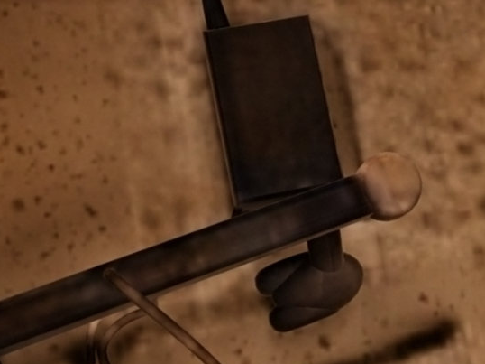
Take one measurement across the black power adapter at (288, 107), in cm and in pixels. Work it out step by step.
True span ≈ 7.2 cm
Endpoints: (218, 122), (328, 100)
Span in pixels = √((328 - 218)² + (122 - 100)²) = 112 px
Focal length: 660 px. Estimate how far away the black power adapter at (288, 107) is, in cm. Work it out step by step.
Depth = focal length × true span / span in pixels = 660 × 7.2 / 112 = 42.4 cm
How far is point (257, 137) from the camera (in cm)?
41.2
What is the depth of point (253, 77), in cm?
41.7
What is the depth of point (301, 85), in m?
0.419
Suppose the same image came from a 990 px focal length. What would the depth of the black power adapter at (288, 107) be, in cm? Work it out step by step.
Depth = focal length × true span / span in pixels = 990 × 7.2 / 112 = 63.6 cm
